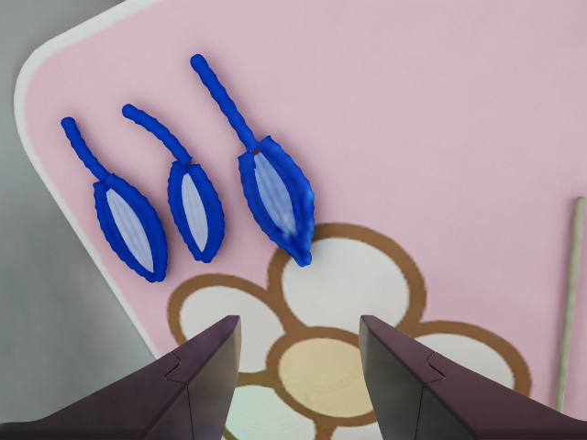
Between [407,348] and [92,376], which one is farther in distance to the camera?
[92,376]

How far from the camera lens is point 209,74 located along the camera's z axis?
0.586 feet

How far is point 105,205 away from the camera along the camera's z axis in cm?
22.0

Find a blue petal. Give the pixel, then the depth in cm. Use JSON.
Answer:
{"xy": [278, 201], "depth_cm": 19.7}

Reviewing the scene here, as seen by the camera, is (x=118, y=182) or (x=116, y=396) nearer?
(x=116, y=396)

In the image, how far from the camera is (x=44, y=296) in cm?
23.3

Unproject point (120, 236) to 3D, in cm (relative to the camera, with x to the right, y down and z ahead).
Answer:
(-8.4, 0.8, 22.8)

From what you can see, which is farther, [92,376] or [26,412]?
[92,376]

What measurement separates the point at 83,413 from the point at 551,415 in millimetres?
79

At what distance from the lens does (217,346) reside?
11.6 cm

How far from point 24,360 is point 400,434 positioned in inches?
7.35

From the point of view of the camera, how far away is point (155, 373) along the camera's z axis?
0.322 ft

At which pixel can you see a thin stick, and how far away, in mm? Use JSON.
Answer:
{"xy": [578, 235], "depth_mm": 175}

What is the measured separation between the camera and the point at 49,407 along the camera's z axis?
230 mm

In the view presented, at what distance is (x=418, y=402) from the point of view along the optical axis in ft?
0.317

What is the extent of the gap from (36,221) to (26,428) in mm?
180

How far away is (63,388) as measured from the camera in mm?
240

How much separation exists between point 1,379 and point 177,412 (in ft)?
0.537

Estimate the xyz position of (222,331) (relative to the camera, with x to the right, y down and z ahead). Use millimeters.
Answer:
(-19, 30, 128)
